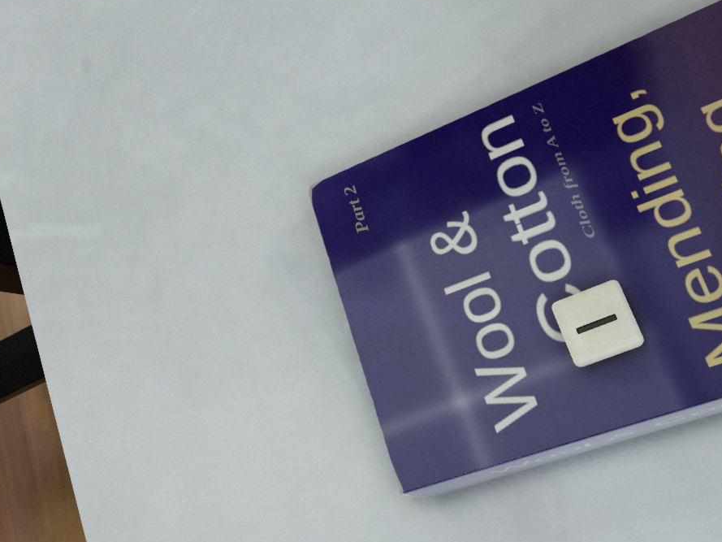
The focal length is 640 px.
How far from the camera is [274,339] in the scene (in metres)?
0.245

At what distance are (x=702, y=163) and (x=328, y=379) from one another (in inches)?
5.52

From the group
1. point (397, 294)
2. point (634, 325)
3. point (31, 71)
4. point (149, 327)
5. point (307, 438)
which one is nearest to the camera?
point (634, 325)

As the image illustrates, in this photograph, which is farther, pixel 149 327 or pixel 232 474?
pixel 149 327

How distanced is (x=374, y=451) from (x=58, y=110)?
21.4 cm

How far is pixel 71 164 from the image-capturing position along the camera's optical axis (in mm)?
296

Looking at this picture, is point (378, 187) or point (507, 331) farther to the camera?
point (378, 187)

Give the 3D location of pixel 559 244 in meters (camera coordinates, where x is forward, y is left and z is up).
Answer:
(0.184, -0.058, 0.007)

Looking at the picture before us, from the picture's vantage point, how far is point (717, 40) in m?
0.177

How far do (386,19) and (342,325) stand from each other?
119 mm

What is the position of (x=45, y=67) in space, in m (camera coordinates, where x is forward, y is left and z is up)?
(0.311, 0.147, 0.095)

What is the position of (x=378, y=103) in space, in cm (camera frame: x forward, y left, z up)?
(24.5, -0.7, 6.3)

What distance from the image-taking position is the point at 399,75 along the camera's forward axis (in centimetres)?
24.4

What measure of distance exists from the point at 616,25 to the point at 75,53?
237mm

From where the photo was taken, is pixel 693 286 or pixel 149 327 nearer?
pixel 693 286

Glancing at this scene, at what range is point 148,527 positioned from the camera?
252 millimetres

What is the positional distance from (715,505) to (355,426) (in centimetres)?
11.7

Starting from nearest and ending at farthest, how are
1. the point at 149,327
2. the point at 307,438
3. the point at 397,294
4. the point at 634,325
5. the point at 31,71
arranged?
the point at 634,325 < the point at 397,294 < the point at 307,438 < the point at 149,327 < the point at 31,71

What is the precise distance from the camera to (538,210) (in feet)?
0.615

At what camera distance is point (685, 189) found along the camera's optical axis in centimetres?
17.4

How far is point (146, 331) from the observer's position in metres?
0.267

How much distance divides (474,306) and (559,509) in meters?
0.072

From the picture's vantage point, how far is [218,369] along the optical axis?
0.252 m
